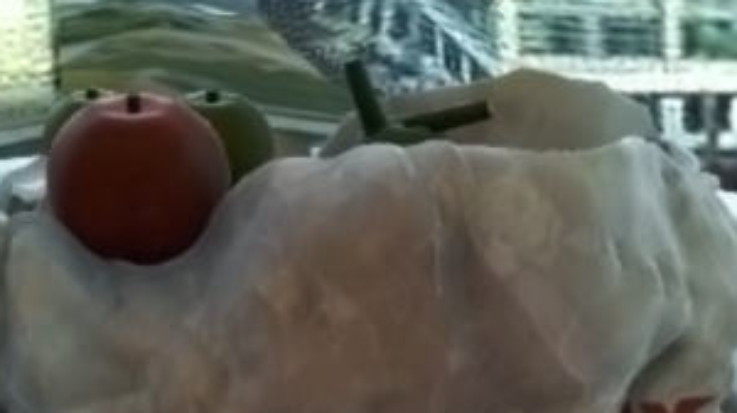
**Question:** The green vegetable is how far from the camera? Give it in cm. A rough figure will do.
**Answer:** 47 cm

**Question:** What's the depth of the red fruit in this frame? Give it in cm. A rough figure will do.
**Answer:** 40 cm

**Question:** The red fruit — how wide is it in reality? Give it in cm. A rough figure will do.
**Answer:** 6 cm

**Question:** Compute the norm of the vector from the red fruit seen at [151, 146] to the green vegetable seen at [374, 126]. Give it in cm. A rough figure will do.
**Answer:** 11 cm

